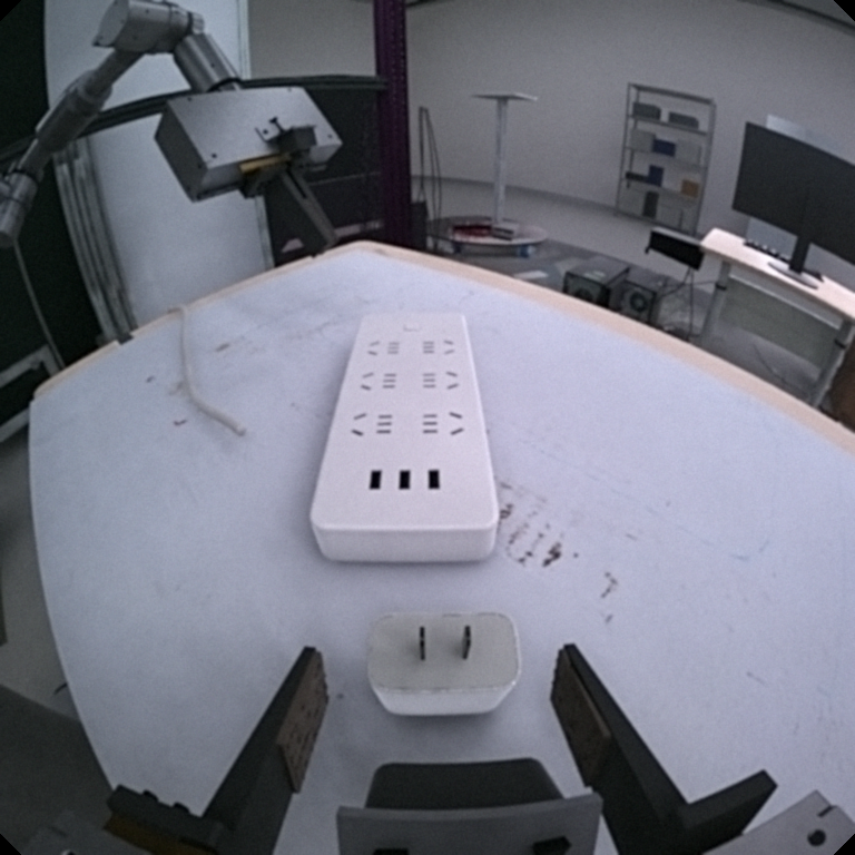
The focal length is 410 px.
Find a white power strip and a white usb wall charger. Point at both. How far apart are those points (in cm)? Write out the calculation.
White power strip: at (387, 458), depth ≈ 20.4 cm
White usb wall charger: at (405, 675), depth ≈ 10.6 cm
Offset in the image plane ≈ 6.0 cm
Depth offset = 20.4 - 10.6 = 9.8 cm
Distance = sqrt(offset in the image plane^2 + depth offset^2) = sqrt(6.0^2 + 9.8^2) = 11.5 cm
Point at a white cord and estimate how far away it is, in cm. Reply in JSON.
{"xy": [227, 420], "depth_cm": 24.9}
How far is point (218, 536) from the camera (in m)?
0.199
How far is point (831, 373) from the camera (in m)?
1.013
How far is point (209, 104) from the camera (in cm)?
21.6
